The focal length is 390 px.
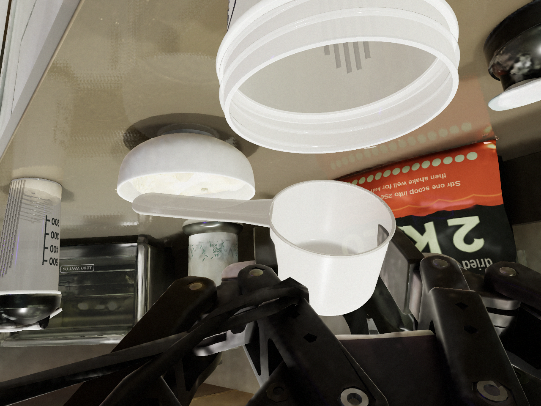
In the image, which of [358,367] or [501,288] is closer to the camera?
[358,367]

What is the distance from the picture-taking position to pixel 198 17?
0.285 meters

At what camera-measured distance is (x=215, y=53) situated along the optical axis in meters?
0.326

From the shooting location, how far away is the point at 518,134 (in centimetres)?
52.3

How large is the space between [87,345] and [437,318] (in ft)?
5.159

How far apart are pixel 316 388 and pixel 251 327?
0.049 metres

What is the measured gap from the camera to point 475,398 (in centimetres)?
7.0

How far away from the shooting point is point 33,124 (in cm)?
43.0

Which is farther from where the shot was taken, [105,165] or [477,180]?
[105,165]

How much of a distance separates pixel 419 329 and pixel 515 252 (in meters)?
0.450

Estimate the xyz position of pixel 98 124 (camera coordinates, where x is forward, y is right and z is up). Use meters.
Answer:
(0.437, -0.193, 0.088)

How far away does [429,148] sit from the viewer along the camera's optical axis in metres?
0.557

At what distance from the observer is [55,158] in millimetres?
527

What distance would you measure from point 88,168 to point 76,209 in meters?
0.265

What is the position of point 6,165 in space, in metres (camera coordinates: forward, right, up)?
(0.545, -0.370, 0.052)

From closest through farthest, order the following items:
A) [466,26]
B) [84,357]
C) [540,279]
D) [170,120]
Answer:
1. [540,279]
2. [466,26]
3. [170,120]
4. [84,357]

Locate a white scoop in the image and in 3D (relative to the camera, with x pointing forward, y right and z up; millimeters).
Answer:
(328, 215), at (179, 27, -6)

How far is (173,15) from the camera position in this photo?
281 mm
